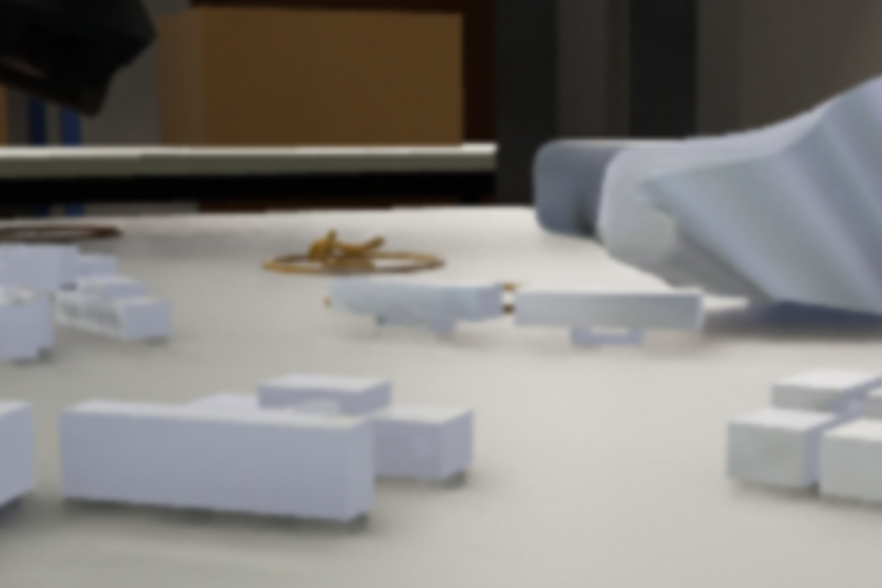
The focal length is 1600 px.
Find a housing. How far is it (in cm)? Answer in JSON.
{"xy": [558, 302], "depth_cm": 24.1}
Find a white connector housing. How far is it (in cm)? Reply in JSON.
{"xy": [414, 295], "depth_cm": 25.3}
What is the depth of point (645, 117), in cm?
99.2
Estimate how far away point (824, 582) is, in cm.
11.8
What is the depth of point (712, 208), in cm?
25.7
